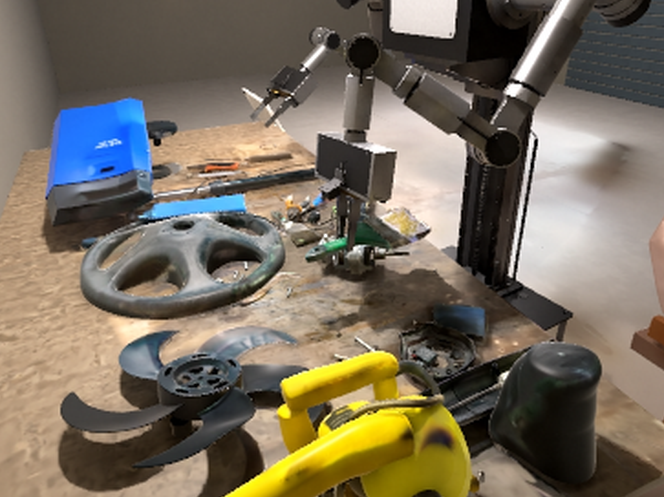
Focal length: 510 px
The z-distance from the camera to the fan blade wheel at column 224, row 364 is 749mm.
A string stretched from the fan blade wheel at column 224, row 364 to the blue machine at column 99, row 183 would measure 621mm.
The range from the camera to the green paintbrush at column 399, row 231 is 915mm.
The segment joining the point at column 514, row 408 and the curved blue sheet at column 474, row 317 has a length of 265mm.
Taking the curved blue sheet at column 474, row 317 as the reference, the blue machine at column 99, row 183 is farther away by 260mm.
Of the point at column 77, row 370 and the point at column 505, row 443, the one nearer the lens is the point at column 505, row 443.
